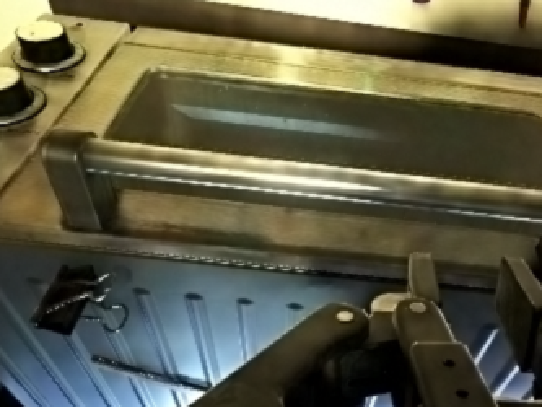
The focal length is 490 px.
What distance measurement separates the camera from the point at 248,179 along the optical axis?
0.23m

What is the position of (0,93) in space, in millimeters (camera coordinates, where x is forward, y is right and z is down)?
(318, -148, -61)

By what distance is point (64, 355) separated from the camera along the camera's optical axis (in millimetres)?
354

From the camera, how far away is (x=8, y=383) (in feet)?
1.31

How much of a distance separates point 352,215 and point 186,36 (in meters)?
0.23

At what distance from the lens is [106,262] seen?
0.886ft

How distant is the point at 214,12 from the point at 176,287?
25.6 centimetres

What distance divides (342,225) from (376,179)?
4.8cm

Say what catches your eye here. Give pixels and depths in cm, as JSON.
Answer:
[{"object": "black binder clip", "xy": [65, 313], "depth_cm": 25.3}]

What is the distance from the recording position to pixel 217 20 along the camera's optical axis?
43.7cm

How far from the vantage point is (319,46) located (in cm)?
43.4

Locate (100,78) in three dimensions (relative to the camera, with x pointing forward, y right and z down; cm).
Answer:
(36.4, -10.9, -8.2)

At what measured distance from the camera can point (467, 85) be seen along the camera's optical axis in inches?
14.74

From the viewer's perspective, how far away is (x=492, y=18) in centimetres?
38.8
